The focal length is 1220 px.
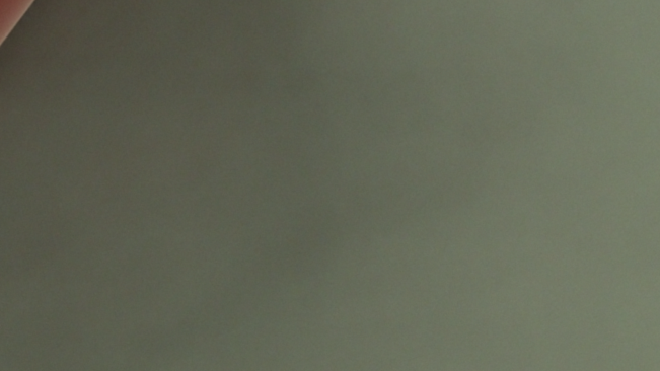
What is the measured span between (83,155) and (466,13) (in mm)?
84

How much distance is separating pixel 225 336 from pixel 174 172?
0.039m

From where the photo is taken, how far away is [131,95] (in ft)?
0.799

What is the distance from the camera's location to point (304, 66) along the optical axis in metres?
0.236

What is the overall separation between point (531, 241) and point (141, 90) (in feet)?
0.274

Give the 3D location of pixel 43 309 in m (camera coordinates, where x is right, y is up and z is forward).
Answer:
(-0.064, -0.028, 0.268)

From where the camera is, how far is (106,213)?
255 mm

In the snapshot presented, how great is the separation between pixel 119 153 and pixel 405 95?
0.060 m

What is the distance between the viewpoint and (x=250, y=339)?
10.36 inches

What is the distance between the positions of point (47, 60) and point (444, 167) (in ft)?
0.269

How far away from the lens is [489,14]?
227mm

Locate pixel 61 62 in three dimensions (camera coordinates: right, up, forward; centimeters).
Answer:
(-5.4, 2.5, 24.3)

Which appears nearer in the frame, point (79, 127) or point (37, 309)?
point (79, 127)

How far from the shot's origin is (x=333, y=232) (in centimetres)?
25.0

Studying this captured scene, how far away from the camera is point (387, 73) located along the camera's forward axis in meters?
0.234

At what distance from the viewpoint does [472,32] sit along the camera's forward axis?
0.228 meters

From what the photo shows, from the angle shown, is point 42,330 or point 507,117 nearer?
point 507,117

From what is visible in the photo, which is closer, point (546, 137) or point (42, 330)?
point (546, 137)

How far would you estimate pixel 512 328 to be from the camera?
0.253 m

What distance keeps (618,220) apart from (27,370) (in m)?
0.135

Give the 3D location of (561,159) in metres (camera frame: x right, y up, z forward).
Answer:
(0.044, 0.005, 0.236)
